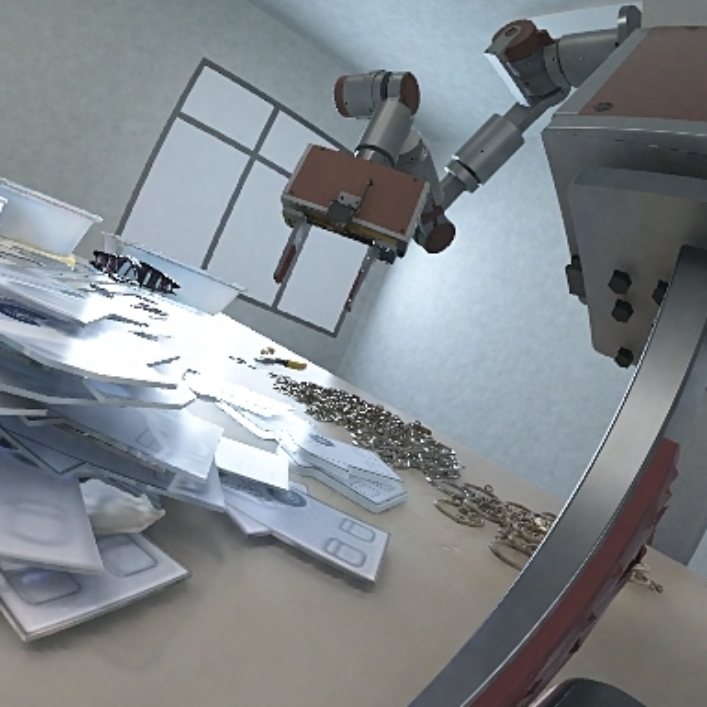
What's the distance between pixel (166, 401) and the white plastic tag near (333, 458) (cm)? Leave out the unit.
11.1
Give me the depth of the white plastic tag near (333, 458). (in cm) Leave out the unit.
17.4
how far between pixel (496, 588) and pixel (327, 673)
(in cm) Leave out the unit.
8.2
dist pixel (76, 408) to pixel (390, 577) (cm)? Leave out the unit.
8.6
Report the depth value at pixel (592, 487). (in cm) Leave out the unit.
3.8
